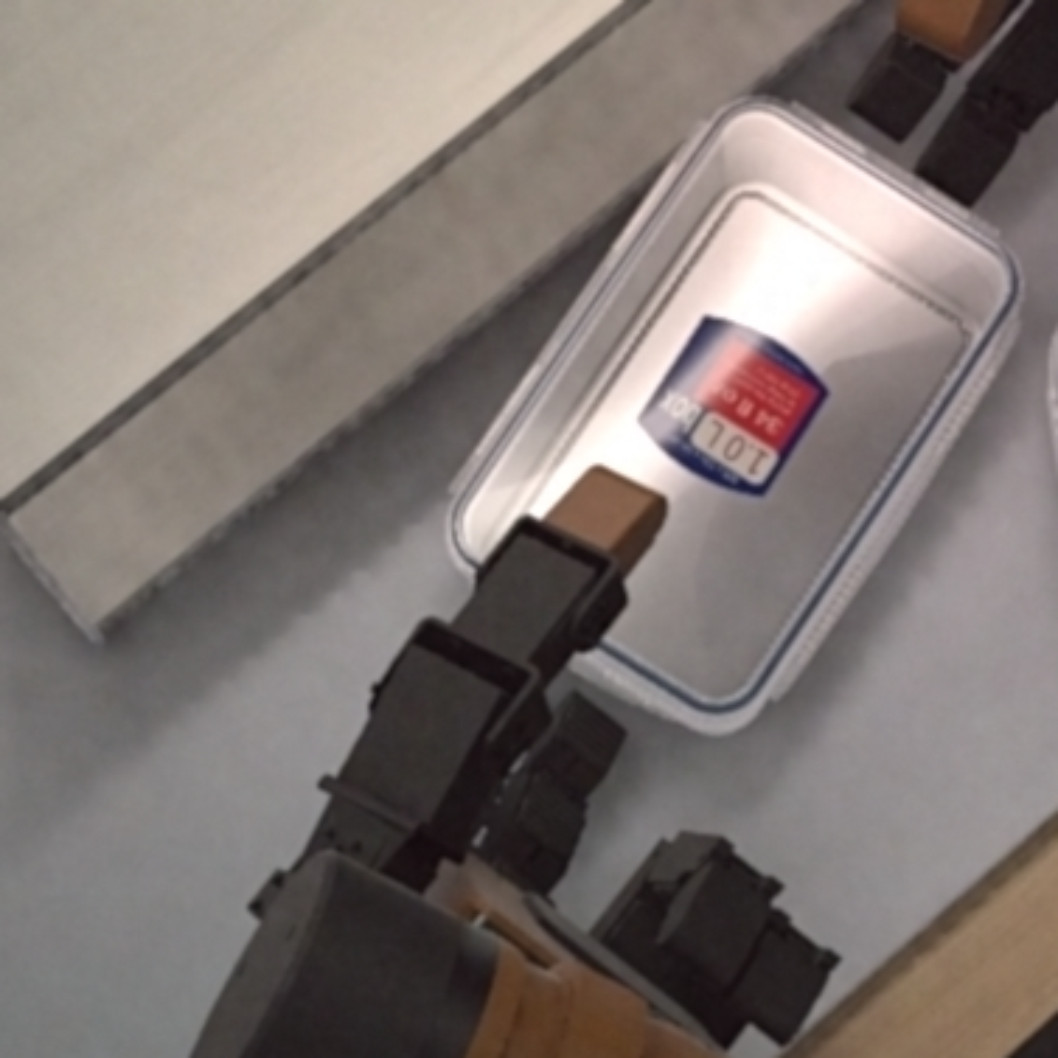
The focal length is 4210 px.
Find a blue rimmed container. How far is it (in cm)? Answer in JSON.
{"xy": [826, 276], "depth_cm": 140.1}
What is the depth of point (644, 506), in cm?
120.4
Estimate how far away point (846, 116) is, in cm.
148.4
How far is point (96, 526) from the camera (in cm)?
142.9
